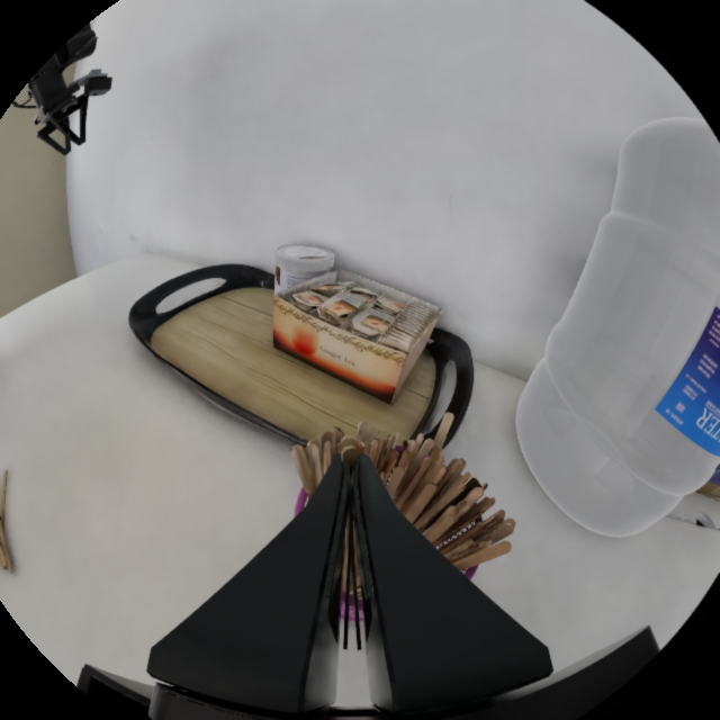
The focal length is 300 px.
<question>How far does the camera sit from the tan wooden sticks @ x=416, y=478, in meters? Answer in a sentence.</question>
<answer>The tan wooden sticks @ x=416, y=478 lies at roughly 0.149 m from the camera.</answer>
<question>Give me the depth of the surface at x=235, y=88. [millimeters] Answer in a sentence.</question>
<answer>Along the camera's viewing axis, the surface at x=235, y=88 is 346 mm out.</answer>
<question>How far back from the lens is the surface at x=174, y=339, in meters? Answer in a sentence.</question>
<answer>From the viewpoint of this photo, the surface at x=174, y=339 is 0.347 m away.</answer>
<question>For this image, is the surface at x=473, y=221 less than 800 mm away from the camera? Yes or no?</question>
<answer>yes</answer>
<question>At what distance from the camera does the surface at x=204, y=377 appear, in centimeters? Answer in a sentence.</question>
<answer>The distance from the camera to the surface at x=204, y=377 is 30.3 cm.</answer>
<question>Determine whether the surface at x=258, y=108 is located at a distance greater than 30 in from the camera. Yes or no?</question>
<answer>no</answer>
